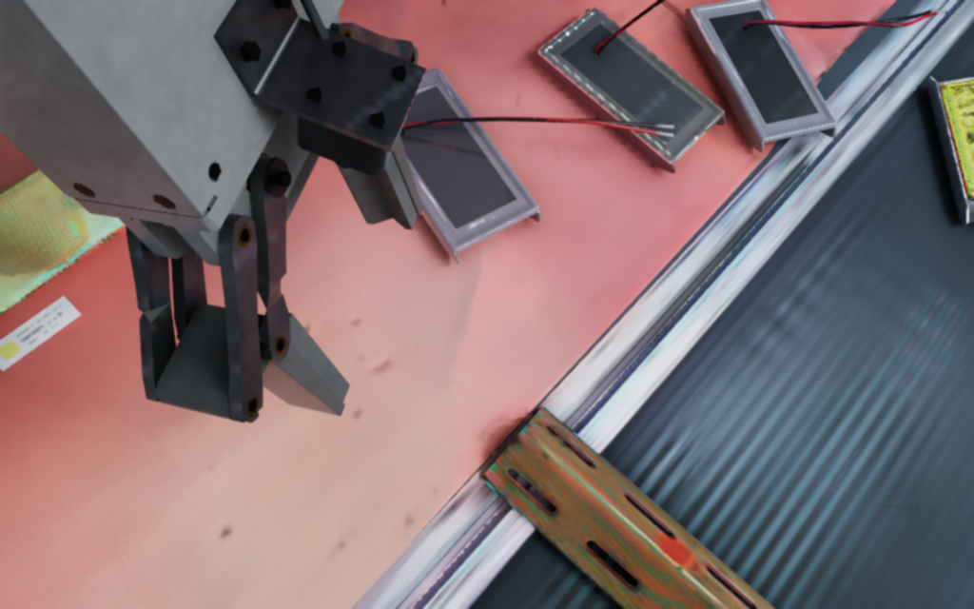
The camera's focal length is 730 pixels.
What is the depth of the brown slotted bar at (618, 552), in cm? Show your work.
Actual size: about 5.0 cm
Edge pixels: (593, 581), (659, 506)
Size in pixels = sqrt((659 - 593)^2 + (581 - 506)^2) = 100 px
Distance from the camera = focal length * actual size / size in pixels = 730 * 5.0 / 100 = 36.5 cm
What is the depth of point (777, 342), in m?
0.422
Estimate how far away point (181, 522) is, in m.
0.332
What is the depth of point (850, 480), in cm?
39.6
